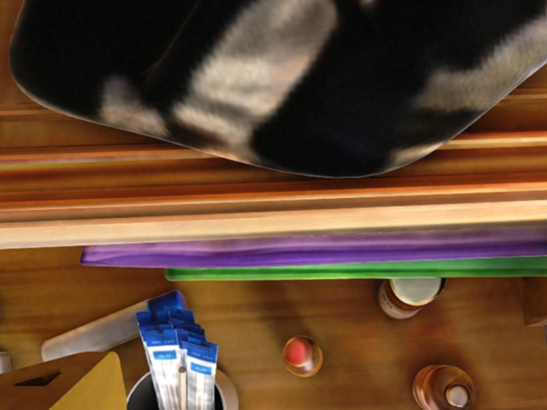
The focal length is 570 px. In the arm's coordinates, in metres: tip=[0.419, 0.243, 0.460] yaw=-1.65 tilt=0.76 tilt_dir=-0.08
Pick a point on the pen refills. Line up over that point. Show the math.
Pen refills: pixel (205, 386)
Going straight down, the gripper lands at: (340, 360)
Error right in the picture ≈ -0.099 m
Error up in the picture ≈ -0.020 m
Picture right, in the arm's axes = (cos(yaw), sin(yaw)) = (cos(-1.65), sin(-1.65)) = (-0.079, -0.997)
Picture up, in the arm's axes = (-sin(yaw), cos(yaw)) = (0.997, -0.079)
Move = error right × picture right + error up × picture up = -0.099 × (-0.079, -0.997) + (-0.020) × (0.997, -0.079) = (-0.012, 0.100) m
New position = tip + move = (0.419, 0.243) + (-0.012, 0.100) = (0.407, 0.343) m
Length of the move = √((-0.012)² + 0.100²) = 0.101 m
Lined up already (within 0.02 m)? 0.101 ≥ 0.02, so no
